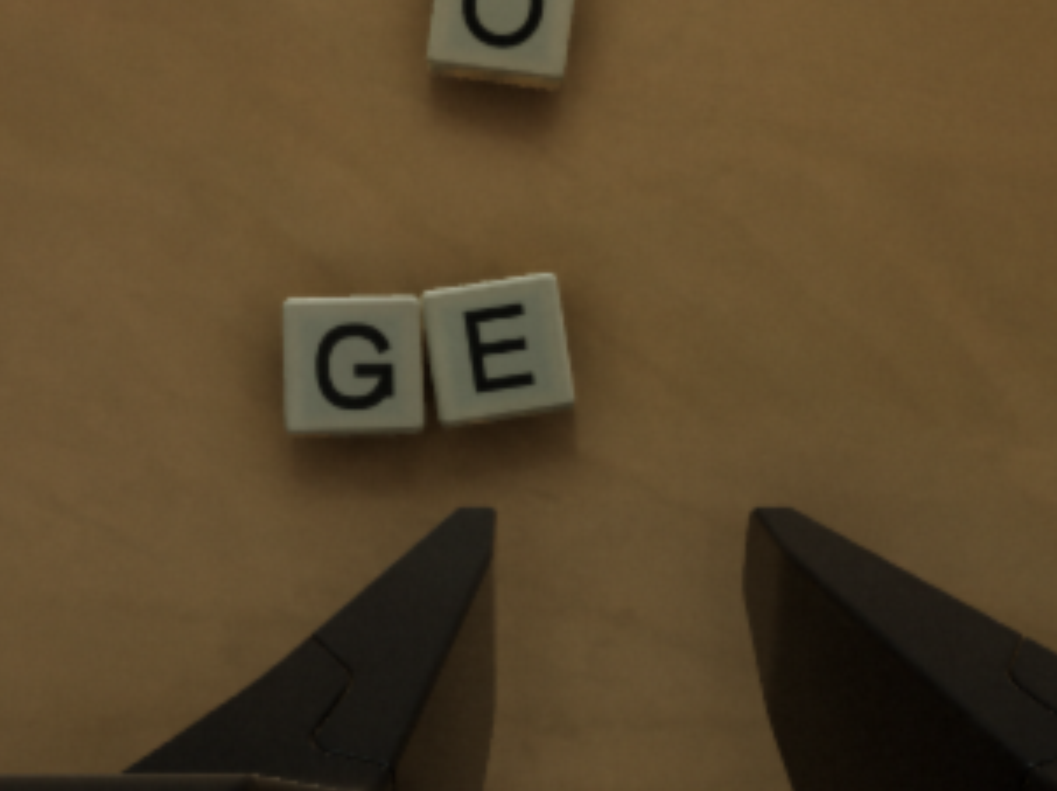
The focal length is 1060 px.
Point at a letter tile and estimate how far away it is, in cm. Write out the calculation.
Location: (481, 33)
Opposite edges: (434, 0), (570, 18)
Size in pixels = sqrt((570 - 434)^2 + (18 - 0)^2) = 137 px
True size: about 1.8 cm
Distance = focal length * true size / size in pixels = 1060 * 1.8 / 137 = 13.9 cm
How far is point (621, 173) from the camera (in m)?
0.145
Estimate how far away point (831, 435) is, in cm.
14.6
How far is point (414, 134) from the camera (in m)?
0.145
